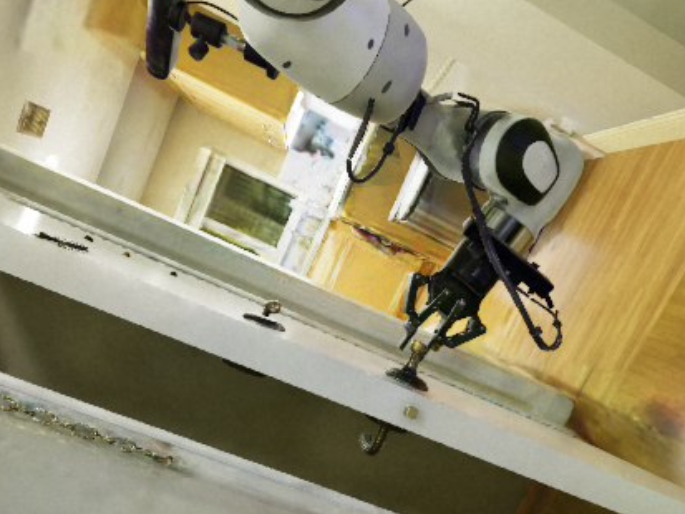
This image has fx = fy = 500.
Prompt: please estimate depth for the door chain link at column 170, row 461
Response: 0.47 m

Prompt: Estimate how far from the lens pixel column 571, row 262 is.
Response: 2.16 m

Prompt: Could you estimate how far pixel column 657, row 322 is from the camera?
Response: 1.53 m

